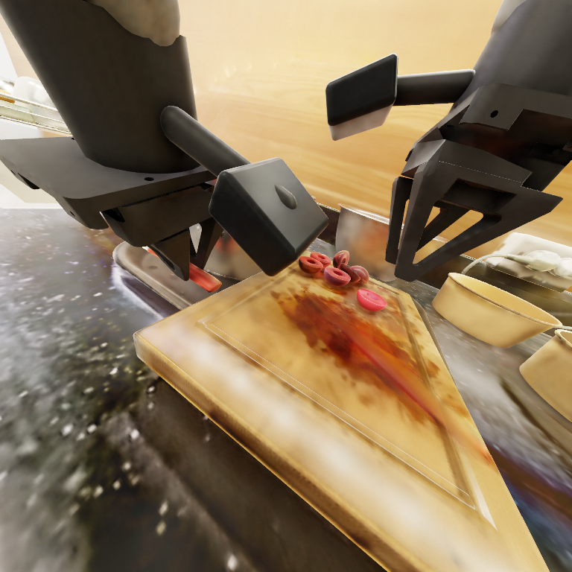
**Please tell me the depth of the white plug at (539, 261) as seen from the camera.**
0.304 m.

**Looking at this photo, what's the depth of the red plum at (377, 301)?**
0.180 m.

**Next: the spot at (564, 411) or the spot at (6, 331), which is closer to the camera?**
The spot at (6, 331).

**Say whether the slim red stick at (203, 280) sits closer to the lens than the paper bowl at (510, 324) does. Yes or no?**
Yes.

